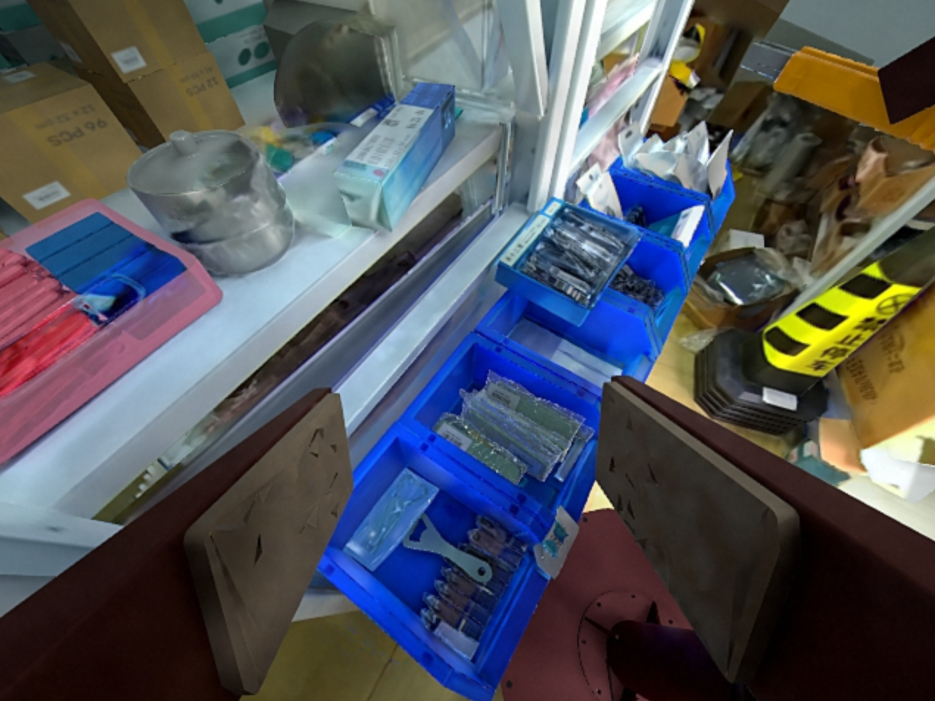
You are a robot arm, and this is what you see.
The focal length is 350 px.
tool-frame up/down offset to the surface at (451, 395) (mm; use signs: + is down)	95
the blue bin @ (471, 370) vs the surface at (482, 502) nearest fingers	surface at (482, 502)
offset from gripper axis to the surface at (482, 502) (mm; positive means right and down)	18, 155
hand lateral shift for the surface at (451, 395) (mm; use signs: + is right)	-9
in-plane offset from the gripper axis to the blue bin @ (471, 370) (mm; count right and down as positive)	14, 75
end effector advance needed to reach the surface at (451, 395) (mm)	280
